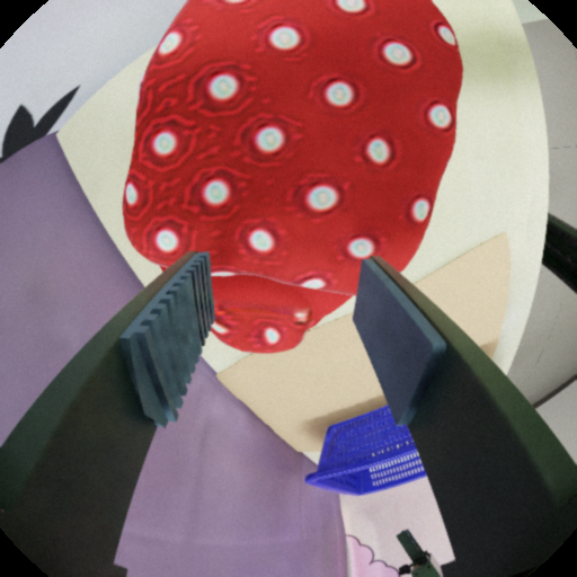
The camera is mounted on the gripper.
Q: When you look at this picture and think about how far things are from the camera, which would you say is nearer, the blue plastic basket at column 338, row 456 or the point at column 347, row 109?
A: The point at column 347, row 109 is nearer.
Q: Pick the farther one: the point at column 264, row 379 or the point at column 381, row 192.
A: The point at column 264, row 379 sits farther back.
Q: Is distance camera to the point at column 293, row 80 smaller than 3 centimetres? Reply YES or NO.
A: NO
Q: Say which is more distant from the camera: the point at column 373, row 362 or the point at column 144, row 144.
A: The point at column 144, row 144 is the farther one.
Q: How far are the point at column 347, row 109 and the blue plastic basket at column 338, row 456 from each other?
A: Best guess: 41.6 centimetres.
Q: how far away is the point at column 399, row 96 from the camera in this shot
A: That's 7.4 centimetres.
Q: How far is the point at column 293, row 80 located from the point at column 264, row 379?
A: About 32.6 centimetres apart.
